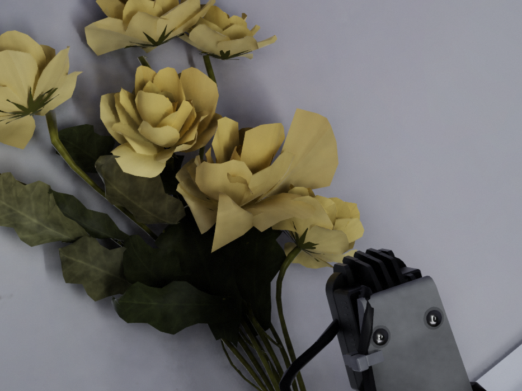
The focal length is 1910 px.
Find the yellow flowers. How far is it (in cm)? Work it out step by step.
Pixel: (229, 251)
Edges: (64, 278), (246, 15)
Span in pixels = √((246 - 64)² + (278 - 15)²) = 320 px
True span ≈ 16.1 cm
Distance = focal length · true span / span in pixels = 1910 · 16.1 / 320 = 96.1 cm
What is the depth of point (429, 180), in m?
0.981
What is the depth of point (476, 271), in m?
0.973
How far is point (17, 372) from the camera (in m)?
0.899
